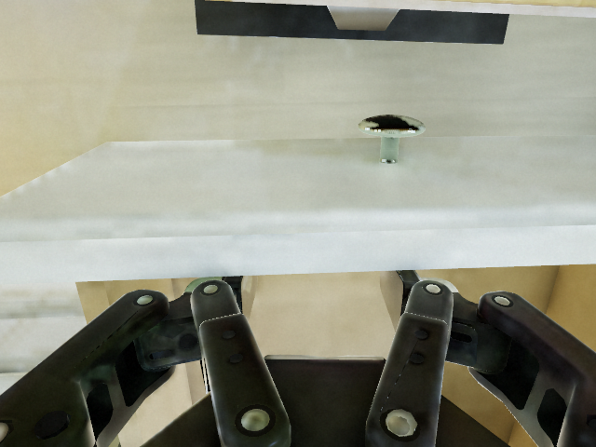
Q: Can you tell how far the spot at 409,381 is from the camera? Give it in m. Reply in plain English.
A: Somewhere near 0.08 metres.
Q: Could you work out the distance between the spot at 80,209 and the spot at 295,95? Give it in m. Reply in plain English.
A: The distance is about 0.86 metres.
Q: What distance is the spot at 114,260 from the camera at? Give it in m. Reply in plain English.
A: Around 0.13 metres.
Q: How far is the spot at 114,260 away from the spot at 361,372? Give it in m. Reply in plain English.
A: Best guess: 0.08 metres.
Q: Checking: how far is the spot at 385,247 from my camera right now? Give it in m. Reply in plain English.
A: I'd say 0.13 metres.
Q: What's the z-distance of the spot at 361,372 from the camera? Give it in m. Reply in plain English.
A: Maybe 0.09 metres.
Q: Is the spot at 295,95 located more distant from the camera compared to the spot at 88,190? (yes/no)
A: Yes
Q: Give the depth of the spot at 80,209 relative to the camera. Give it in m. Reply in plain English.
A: 0.14 metres or so.
